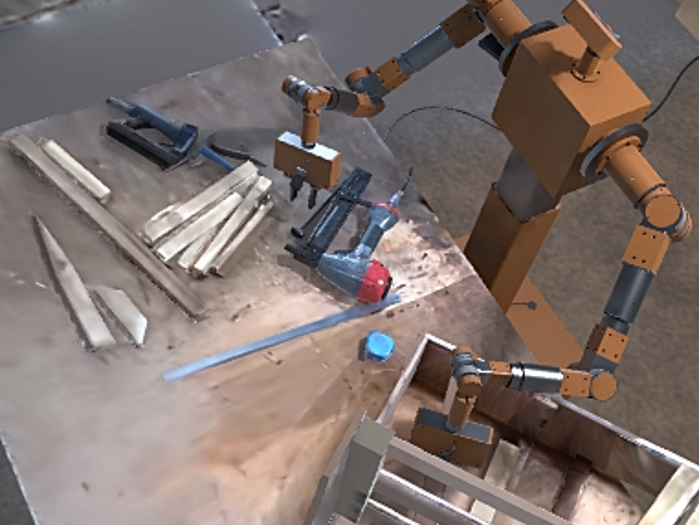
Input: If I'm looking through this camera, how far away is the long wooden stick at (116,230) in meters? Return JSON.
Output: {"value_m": 2.8}
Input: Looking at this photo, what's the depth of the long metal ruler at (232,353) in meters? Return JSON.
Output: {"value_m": 2.7}
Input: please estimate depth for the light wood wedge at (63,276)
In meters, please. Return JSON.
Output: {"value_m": 2.7}
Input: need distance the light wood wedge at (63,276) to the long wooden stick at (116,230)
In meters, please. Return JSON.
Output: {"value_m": 0.2}
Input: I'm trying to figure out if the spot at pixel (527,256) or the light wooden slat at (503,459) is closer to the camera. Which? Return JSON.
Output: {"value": "light wooden slat at (503,459)"}
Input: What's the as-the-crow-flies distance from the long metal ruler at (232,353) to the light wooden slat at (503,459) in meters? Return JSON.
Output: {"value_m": 0.7}
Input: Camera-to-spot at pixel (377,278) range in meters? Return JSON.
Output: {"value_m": 2.8}
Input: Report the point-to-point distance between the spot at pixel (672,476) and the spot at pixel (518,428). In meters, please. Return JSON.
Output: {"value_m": 0.4}
